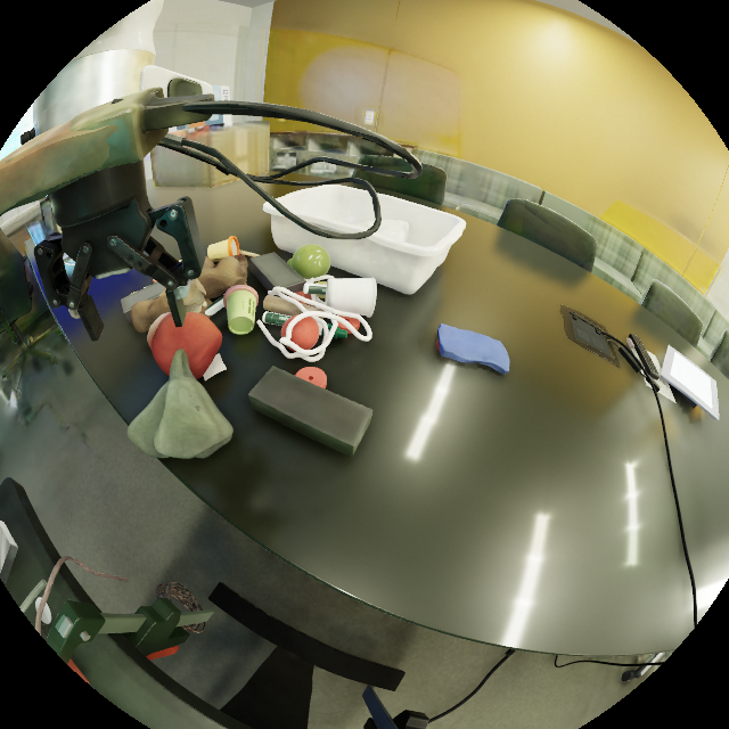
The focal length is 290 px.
(1) Looking at this photo, is the dark grey block at 313,407 farther from the camera than the tablet at 678,369?
Solution: No.
(2) I'm wondering how far the white cup at 352,301 is from the dark grey block at 313,407. Report lengths in centimeters. Leave out the unit.
Solution: 17.4
(3) Please tell me the depth of the white cup at 352,301 as seen from the camera. Report lengths in centimeters. Leave out the unit.
Solution: 39.3
(4) Distance of the point at 198,480 from the lens? Report lengths in centimeters. Leave out the unit.
Solution: 23.2
(5) Any idea how far the point at 621,550 is from the tablet at 678,369? Report lengths in centimeters. Leave out the unit.
Solution: 66.3
